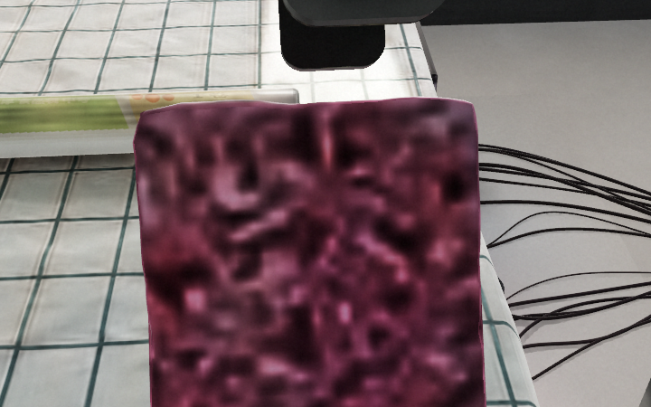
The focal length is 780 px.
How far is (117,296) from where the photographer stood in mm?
399

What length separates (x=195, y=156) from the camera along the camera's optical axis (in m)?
0.14

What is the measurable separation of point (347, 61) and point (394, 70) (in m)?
0.42

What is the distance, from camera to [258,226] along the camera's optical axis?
137mm

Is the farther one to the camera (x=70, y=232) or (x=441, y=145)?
(x=70, y=232)

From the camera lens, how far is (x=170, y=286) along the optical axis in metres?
0.14

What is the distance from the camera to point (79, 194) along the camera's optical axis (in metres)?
0.46

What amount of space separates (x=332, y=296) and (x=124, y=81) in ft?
1.53

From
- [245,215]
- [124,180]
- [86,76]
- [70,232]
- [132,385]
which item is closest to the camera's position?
[245,215]

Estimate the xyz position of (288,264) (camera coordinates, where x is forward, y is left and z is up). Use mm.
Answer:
(137, 6, -11)

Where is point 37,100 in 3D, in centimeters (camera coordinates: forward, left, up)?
(47.7, 17.4, 6.2)

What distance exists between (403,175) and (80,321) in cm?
29.0

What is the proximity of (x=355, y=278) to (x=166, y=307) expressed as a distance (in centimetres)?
3.4

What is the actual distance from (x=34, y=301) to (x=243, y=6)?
1.152ft

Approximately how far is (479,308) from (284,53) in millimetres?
66

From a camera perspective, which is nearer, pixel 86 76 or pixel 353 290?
pixel 353 290

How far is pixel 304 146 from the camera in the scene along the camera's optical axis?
13.6 centimetres

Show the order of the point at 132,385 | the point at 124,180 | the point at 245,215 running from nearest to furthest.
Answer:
the point at 245,215
the point at 132,385
the point at 124,180

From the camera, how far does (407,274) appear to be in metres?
0.14

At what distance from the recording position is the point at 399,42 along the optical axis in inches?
24.14

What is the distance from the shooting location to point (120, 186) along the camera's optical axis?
1.542ft

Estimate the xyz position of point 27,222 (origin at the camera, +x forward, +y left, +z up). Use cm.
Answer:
(44.4, 16.9, -1.1)

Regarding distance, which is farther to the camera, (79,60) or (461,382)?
(79,60)
